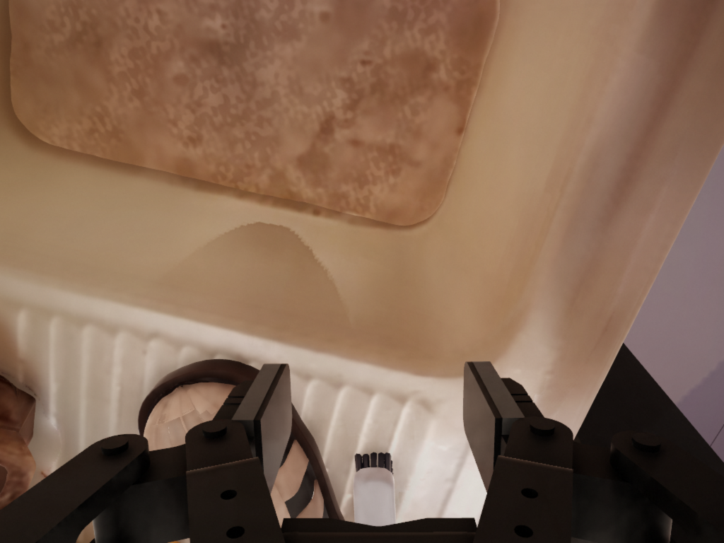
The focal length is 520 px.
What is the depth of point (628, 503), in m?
0.099
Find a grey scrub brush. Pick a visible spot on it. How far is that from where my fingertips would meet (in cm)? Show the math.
Where the fingertips would meet: pixel (376, 398), depth ~ 15.1 cm
Grey scrub brush: pixel (366, 479), depth ~ 31.5 cm
Forward = object depth - fingertip depth = 31.5 - 15.1 = 16.4 cm
Right of the fingertips ~ -0.2 cm
Down from the fingertips ~ 8.8 cm
Total distance = sqrt(forward**2 + right**2 + down**2) = sqrt(16.4**2 + (-0.2)**2 + 8.8**2) = 18.6 cm
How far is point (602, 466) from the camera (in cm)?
10.3
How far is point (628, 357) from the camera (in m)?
0.618
